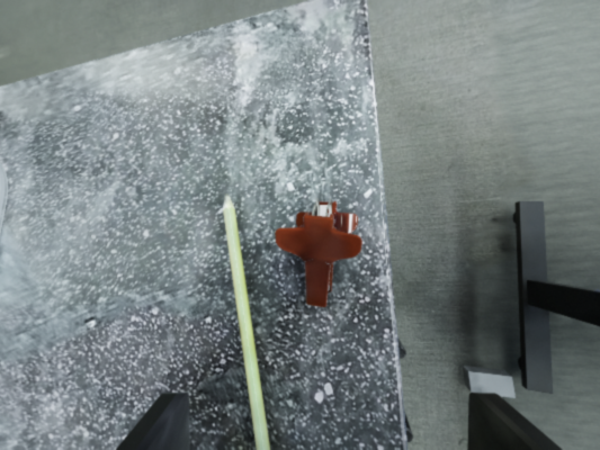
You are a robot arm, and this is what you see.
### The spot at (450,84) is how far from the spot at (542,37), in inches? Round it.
14

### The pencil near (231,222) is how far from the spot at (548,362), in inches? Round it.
43

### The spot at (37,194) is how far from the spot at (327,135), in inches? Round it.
10

